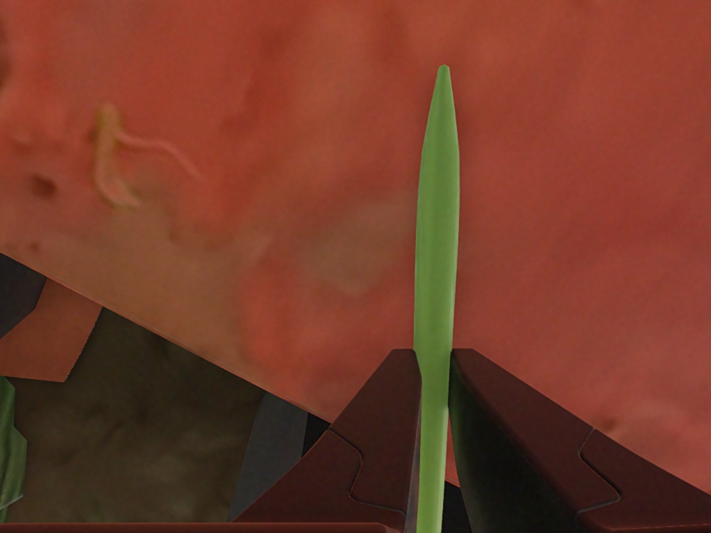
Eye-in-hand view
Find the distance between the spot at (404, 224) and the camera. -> Roughly 132 mm.
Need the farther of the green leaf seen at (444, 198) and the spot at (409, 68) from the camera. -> The more distant is the spot at (409, 68).
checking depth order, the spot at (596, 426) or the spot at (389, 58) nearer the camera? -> The nearer one is the spot at (389, 58).
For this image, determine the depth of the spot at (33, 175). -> Its depth is about 129 mm.
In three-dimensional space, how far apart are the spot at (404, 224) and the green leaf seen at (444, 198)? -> Looks like 39 mm.
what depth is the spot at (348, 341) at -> It's roughly 143 mm from the lens.
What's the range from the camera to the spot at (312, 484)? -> It's about 62 mm away.
